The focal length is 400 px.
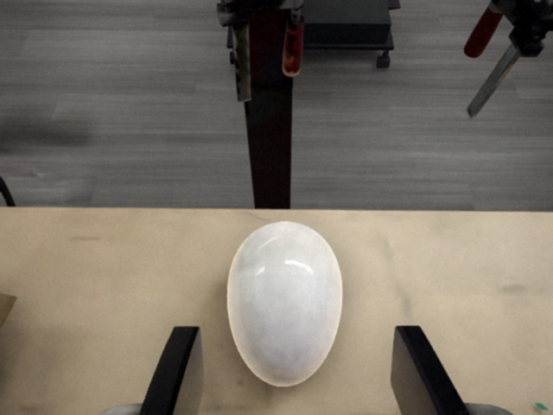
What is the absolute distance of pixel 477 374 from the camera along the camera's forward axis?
0.544 feet

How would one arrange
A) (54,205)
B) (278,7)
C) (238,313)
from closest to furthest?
(238,313)
(278,7)
(54,205)

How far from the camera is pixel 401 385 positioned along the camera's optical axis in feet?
0.360

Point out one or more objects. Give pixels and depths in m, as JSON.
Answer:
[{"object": "egg", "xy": [286, 308], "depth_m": 0.135}]

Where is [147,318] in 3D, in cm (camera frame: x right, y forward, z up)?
(-5.7, 17.6, -4.9)

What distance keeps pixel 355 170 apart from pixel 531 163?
0.602 metres

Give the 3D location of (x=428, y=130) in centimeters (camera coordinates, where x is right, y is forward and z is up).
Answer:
(53.9, 141.6, 27.2)

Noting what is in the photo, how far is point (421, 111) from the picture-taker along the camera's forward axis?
1.460 meters

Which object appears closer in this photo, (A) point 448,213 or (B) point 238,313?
(B) point 238,313

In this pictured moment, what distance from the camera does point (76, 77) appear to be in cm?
153.2

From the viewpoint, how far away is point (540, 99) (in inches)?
58.63

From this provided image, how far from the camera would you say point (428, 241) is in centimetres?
19.4

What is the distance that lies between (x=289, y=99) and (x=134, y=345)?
0.531m

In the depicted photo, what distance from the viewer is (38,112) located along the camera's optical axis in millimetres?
1446

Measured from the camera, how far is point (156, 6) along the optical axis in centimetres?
173.8

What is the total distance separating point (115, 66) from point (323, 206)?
3.281 feet

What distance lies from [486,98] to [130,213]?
1.570ft

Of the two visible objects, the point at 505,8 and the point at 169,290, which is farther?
the point at 505,8
